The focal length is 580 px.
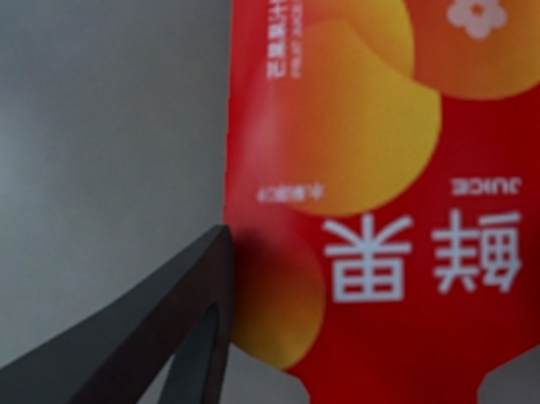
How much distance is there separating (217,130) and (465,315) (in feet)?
0.327

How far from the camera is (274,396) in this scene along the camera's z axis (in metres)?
0.171

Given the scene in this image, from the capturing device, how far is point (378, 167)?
0.365 ft

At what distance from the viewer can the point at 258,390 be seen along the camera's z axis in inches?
6.77

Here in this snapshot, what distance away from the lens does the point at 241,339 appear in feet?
0.391

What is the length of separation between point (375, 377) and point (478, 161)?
0.046 m

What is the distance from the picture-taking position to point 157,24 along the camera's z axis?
18.9cm

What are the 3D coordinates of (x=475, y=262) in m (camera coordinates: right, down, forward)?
(0.040, 0.012, 0.109)

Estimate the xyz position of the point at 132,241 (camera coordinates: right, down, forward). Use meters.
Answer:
(-0.039, 0.011, 0.183)

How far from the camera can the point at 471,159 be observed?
108 mm

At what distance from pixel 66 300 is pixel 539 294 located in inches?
5.26

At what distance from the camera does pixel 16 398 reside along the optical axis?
0.068 meters

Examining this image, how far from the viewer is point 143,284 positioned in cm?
9.2
